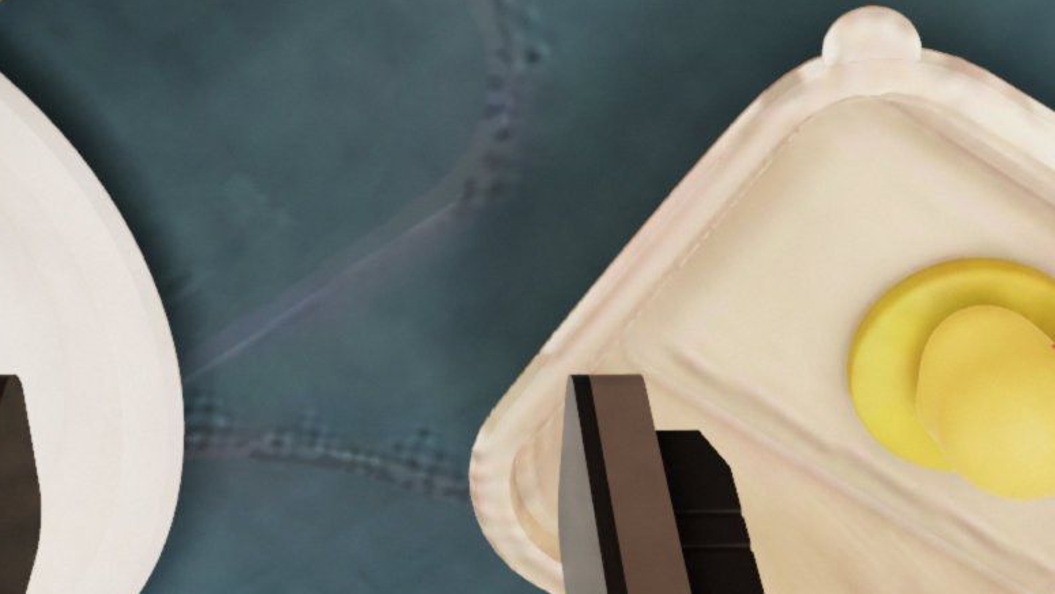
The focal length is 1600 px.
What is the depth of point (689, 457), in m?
0.145
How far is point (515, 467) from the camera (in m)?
0.296
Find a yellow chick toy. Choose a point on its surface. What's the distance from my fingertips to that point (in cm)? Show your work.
Where the fingertips would meet: at (294, 467), depth ~ 15.4 cm
Yellow chick toy: at (1020, 408), depth ~ 29.0 cm
Forward = object depth - fingertip depth = 29.0 - 15.4 = 13.6 cm
Right of the fingertips ~ 12.2 cm
Down from the fingertips ~ 1.1 cm
Distance = sqrt(forward**2 + right**2 + down**2) = sqrt(13.6**2 + 12.2**2 + 1.1**2) = 18.3 cm
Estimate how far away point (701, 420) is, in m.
0.338
